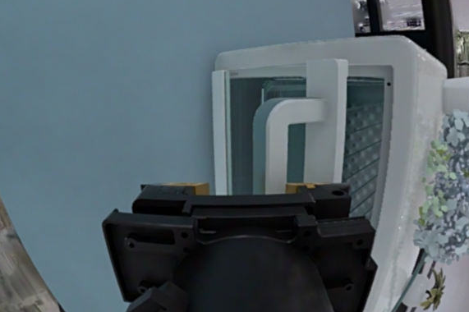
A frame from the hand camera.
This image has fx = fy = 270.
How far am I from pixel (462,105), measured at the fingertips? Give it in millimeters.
About 312 millimeters from pixel (462,105).
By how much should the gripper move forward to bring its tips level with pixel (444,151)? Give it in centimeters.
Close to 3.5 centimeters.
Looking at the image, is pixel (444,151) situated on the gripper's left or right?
I'd say right.
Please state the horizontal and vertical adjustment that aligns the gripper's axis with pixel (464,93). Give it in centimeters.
It's 28.6 centimeters to the right and 7.4 centimeters up in the gripper's frame.
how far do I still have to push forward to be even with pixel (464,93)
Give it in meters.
Around 0.095 meters to go.
